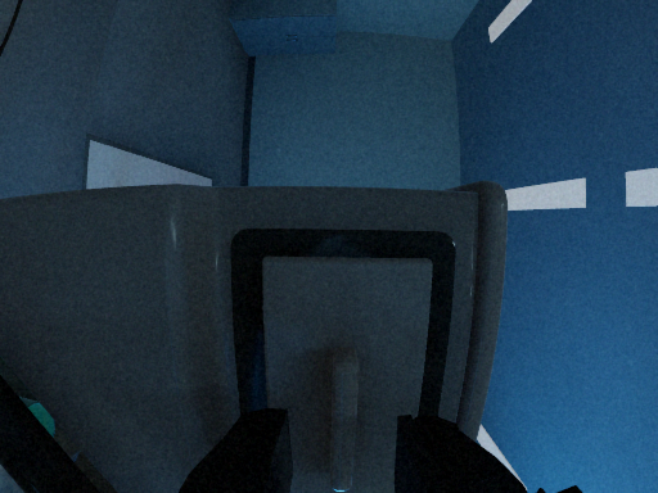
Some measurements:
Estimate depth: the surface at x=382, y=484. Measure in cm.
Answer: 10.0 cm
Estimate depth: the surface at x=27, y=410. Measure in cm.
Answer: 8.7 cm
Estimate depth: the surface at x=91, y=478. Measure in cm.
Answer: 23.2 cm
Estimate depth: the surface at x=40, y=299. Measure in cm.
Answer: 8.4 cm
